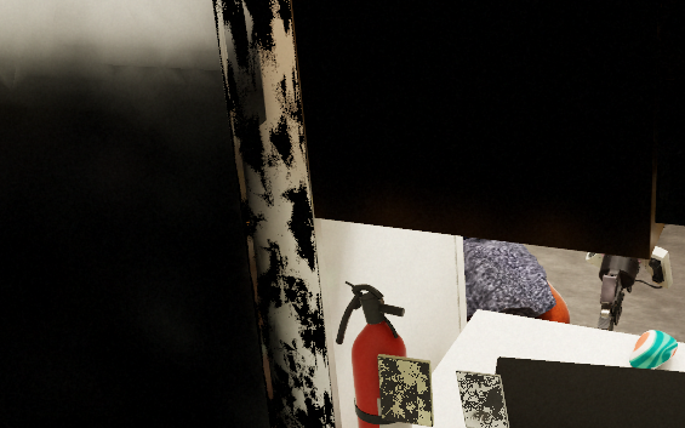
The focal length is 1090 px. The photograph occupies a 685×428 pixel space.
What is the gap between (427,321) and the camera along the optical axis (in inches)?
87.22

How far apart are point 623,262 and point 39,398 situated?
47.27 inches

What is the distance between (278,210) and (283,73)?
213 millimetres

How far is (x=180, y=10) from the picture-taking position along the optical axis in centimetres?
150.4

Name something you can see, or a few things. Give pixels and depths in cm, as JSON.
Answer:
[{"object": "green striped toy", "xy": [649, 348], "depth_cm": 199.9}]

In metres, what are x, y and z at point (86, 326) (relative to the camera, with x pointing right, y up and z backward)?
(-0.440, -0.194, -1.867)

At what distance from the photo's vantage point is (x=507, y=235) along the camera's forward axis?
1415 mm

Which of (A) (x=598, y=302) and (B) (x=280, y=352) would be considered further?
(A) (x=598, y=302)

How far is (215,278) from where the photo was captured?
1.694 metres

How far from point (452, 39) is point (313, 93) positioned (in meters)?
0.215

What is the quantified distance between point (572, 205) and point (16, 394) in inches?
46.20

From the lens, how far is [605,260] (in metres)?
2.310

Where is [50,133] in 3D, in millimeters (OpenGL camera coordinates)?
(-460, 126, -1708)

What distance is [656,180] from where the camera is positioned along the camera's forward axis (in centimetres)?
129.9

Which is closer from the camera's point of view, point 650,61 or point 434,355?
point 650,61

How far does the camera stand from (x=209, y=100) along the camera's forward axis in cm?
155.0

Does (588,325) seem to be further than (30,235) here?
Yes

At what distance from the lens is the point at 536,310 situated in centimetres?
289.9
